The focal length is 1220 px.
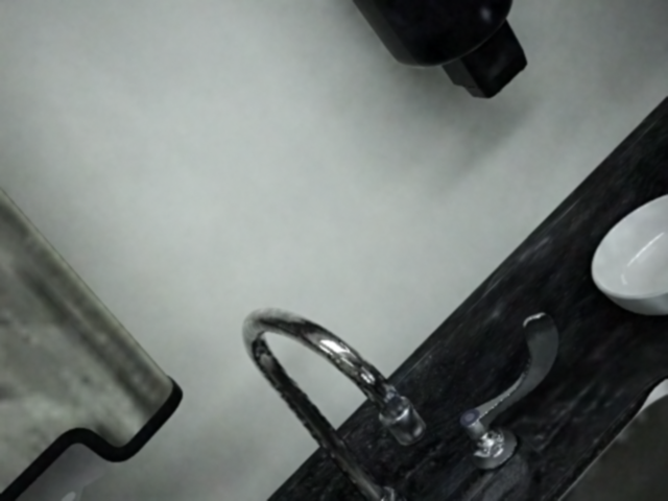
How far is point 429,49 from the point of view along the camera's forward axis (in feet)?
2.98

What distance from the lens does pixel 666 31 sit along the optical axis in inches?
44.53

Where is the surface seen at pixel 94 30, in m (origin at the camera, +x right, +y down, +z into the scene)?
(-0.173, -0.159, 0.878)

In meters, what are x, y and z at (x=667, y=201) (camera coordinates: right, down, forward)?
(0.304, -0.044, 1.109)

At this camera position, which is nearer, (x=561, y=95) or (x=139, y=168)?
(x=139, y=168)

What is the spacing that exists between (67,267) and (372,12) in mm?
332

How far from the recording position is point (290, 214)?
0.98 metres

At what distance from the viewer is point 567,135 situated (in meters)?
1.10

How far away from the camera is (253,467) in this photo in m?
1.00

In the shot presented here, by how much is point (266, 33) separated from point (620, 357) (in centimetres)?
41.5

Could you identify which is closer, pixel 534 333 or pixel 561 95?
pixel 534 333

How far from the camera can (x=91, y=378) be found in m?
0.71

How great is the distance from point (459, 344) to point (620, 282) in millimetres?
163

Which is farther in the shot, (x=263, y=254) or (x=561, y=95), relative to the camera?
(x=561, y=95)

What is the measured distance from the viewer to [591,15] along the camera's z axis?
108.7cm

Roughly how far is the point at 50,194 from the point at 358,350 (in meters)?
0.30

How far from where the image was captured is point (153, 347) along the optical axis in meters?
0.94

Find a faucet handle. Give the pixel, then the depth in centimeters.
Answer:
[539, 365], 99.7 centimeters
